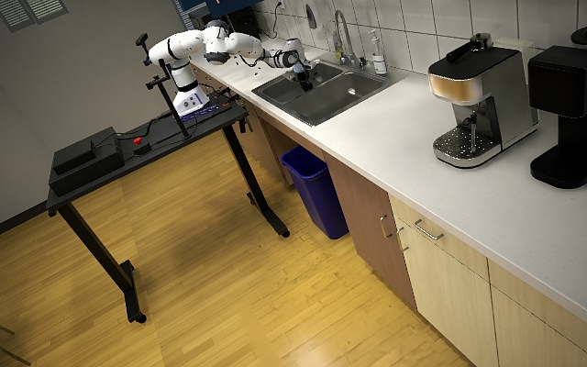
Along the viewing direction, how far away is the faucet spout seen at (348,41) in cm?
The faucet spout seen at (348,41) sits about 230 centimetres away.
Along the viewing direction, how far away is the clear pump bottle seen at (378,51) in cm?
The clear pump bottle seen at (378,51) sits about 208 centimetres away.
Along the viewing direction, how far away is the low door seen at (453,316) in cm?
The low door seen at (453,316) sits about 157 centimetres away.
Along the viewing direction, how far away is the espresso machine seen at (496,109) in cm?
The espresso machine seen at (496,109) sits about 126 centimetres away.
Along the viewing direction, how far away is the spot at (249,0) in cm?
The spot at (249,0) sits about 168 centimetres away.
Along the viewing direction, how far away is the spot at (507,74) in cm?
The spot at (507,74) sits about 122 centimetres away.
